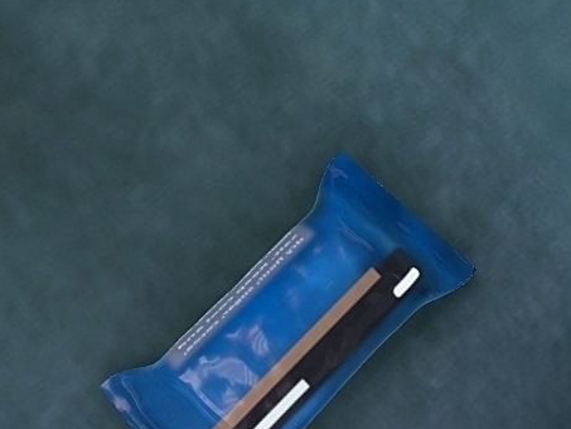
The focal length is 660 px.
Prompt: Let me know the depth of the spot at 552,329. No need to be exact.
Response: approximately 0.25m

Prompt: Let me know the depth of the blue snack bar at 227,396. No need to be exact.
Response: approximately 0.20m

Prompt: Let me know the depth of the spot at 6,326. No need to be exact.
Response: approximately 0.24m

Prompt: Let me know the depth of the spot at 547,316. No need to be exact.
Response: approximately 0.25m

Prompt: Let me know the depth of the spot at 243,321. No need to be exact.
Response: approximately 0.21m

Prompt: Let me know the depth of the spot at 134,372. No need to be exact.
Response: approximately 0.22m

